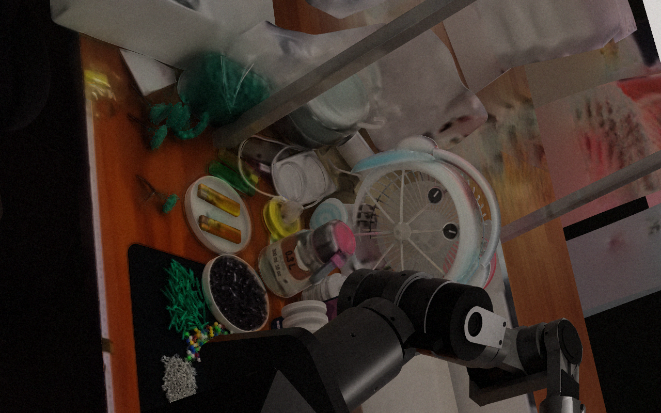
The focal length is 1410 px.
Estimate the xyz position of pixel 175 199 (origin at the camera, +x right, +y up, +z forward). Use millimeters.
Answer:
(-211, 10, 1920)

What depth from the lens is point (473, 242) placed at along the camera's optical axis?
6.641 feet

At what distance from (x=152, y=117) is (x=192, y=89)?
0.325ft

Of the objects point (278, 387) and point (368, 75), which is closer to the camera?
point (278, 387)

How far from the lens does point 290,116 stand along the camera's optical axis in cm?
217.4

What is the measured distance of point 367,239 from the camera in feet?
7.178

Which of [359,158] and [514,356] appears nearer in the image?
[514,356]

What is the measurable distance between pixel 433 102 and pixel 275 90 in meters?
0.371

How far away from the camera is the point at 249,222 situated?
80.29 inches

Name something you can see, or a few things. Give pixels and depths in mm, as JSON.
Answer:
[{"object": "green tubes", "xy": [175, 281], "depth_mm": 1881}, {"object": "white paper", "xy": [156, 79], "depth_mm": 2030}, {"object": "black tube beads", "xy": [224, 287], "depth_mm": 1936}, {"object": "white cable", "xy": [296, 147], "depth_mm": 2203}]

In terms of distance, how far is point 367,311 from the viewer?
135.9 cm

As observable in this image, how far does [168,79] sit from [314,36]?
223 mm

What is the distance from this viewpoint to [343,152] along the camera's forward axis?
2285 mm

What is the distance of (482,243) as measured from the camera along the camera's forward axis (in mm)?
2108

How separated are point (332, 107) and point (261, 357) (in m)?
0.947

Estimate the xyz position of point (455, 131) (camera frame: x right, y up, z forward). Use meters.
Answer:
(0.209, 0.126, 2.355)

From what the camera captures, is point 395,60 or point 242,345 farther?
point 395,60

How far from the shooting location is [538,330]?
1.677 meters
